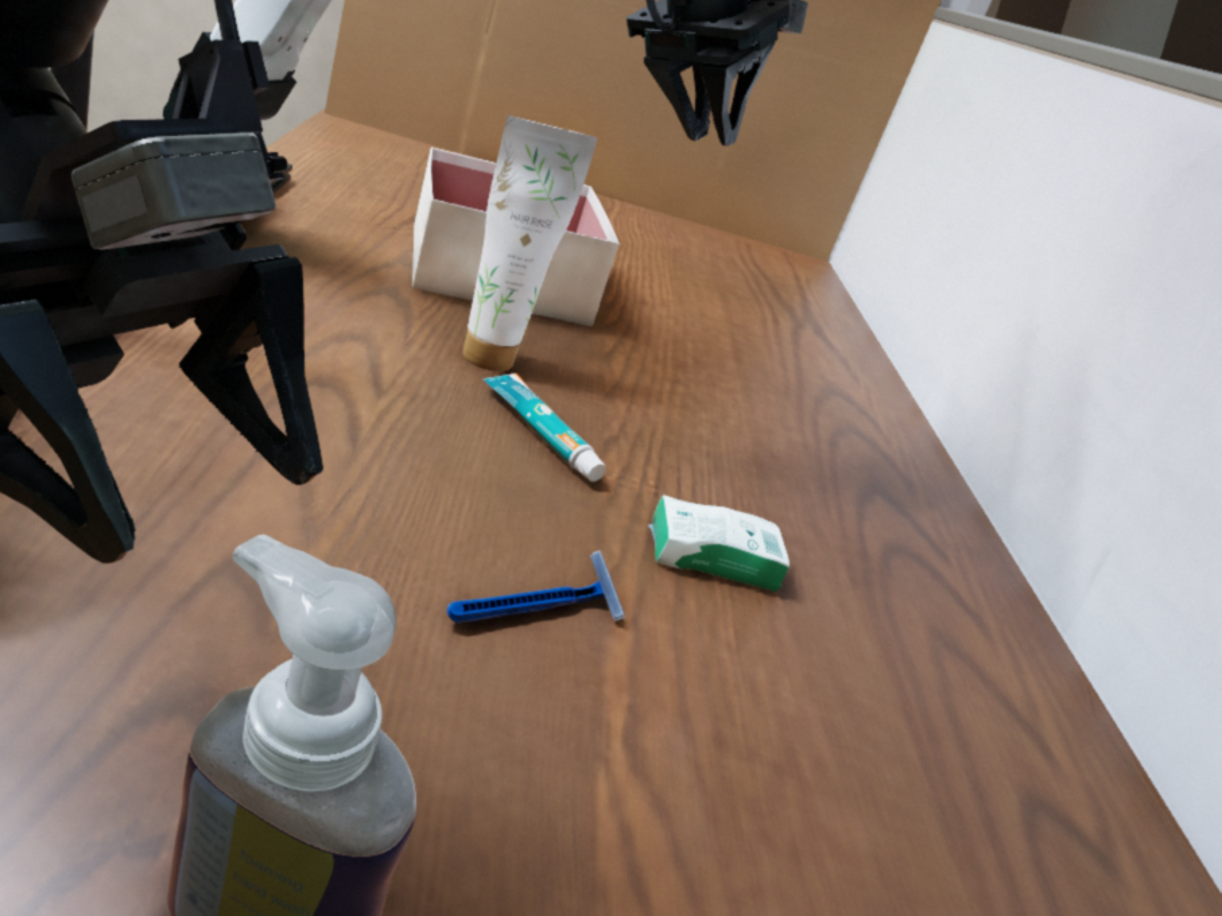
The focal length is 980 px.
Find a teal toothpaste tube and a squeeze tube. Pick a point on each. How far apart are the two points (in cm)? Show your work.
Teal toothpaste tube: pixel (536, 418), depth: about 76.3 cm
Squeeze tube: pixel (524, 178), depth: about 78.5 cm
Gap in the image plane: about 19.2 cm
Depth gap = 78.5 - 76.3 = 2.2 cm
Total distance = sqrt(gap in the image plane^2 + depth gap^2) = sqrt(19.2^2 + 2.2^2) = 19.3 cm
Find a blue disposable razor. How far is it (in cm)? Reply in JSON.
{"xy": [499, 609], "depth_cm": 55.8}
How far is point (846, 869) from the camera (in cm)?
47.5
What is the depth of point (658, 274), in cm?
121.4
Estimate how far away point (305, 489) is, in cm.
62.6
